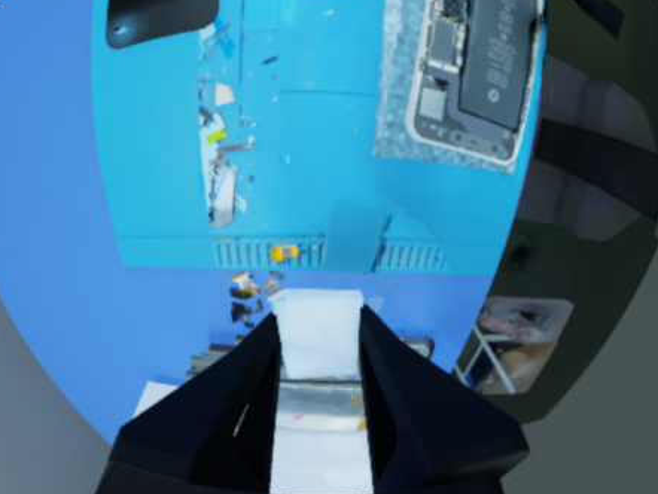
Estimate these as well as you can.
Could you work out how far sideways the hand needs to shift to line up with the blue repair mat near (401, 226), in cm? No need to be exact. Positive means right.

+5

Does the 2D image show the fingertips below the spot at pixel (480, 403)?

no

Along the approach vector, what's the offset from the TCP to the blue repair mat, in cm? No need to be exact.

8

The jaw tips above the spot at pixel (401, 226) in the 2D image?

no

